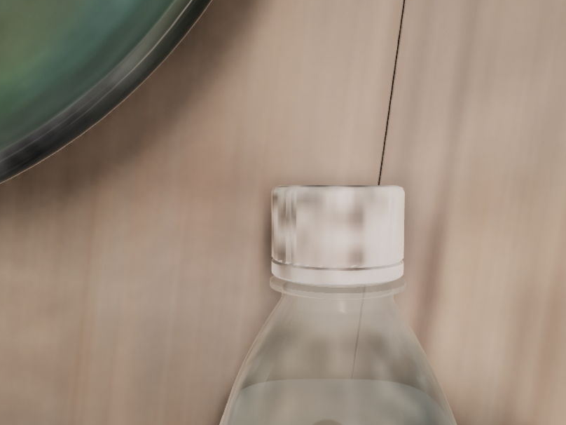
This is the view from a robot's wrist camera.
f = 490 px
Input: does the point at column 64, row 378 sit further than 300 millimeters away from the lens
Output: no
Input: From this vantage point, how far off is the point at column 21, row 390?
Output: 143 millimeters
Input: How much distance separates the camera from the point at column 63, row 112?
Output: 89 millimeters
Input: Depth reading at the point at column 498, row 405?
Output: 138 millimeters
